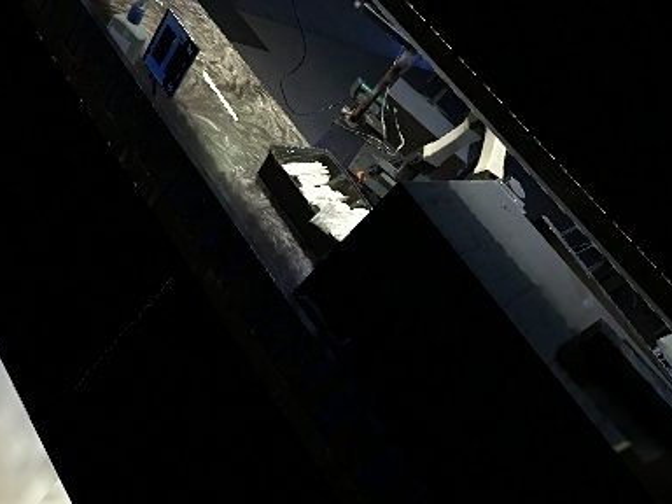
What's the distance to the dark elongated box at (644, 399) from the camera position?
824 mm

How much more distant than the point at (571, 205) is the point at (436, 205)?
261 mm

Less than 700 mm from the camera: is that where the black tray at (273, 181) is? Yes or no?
No

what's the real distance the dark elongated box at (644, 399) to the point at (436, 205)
434 mm

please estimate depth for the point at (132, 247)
1085 mm

